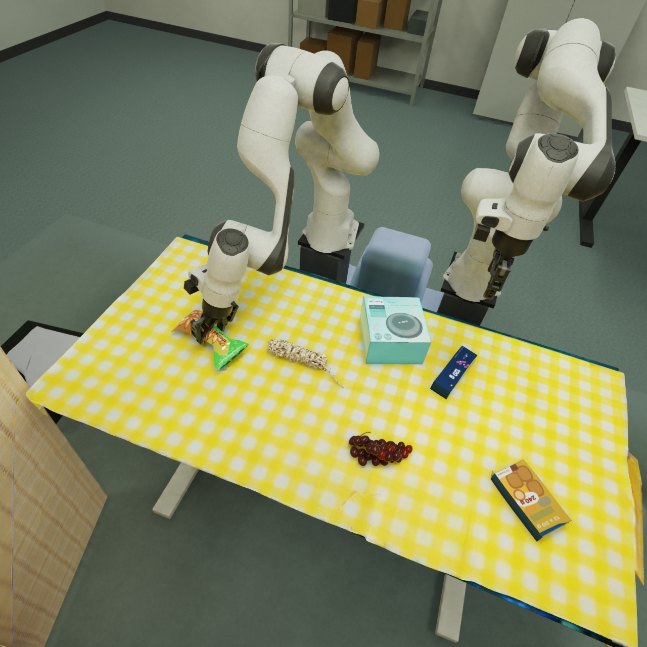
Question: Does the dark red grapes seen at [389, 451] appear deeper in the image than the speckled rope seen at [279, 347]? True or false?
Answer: false

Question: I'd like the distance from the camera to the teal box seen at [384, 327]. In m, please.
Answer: 1.202

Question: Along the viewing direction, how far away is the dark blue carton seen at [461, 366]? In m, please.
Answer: 1.210

